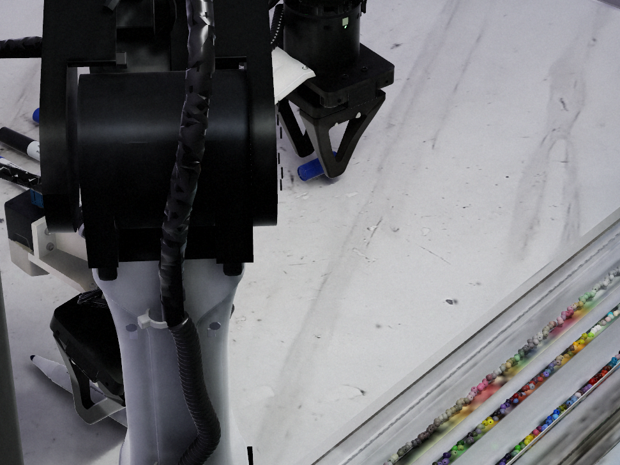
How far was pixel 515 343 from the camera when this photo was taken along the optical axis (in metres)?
1.223

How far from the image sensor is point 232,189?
661 millimetres

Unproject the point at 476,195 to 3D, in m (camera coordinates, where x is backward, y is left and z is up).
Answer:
(-1.340, -0.129, 0.029)

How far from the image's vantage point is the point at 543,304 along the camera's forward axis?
127.4 cm

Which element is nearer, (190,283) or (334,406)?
(190,283)

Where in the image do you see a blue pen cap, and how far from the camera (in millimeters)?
(311,172), 1347 millimeters

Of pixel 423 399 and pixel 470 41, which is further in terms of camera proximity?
pixel 470 41

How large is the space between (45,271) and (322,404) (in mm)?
204

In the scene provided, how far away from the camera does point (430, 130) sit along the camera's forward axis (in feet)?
4.645

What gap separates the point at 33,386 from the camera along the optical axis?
115.4 cm

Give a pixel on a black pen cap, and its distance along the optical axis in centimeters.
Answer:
(2,136), 138.4 centimeters

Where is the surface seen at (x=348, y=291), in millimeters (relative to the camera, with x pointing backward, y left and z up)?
(-1241, -28, -43)

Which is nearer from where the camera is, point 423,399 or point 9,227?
point 9,227

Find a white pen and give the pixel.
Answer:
(62, 379)

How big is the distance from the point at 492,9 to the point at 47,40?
0.955 m

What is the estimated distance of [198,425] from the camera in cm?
74.9

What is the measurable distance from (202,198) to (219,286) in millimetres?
53

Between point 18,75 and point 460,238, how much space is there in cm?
43.2

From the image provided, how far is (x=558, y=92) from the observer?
1.466 meters

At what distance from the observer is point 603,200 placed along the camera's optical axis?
1337 mm
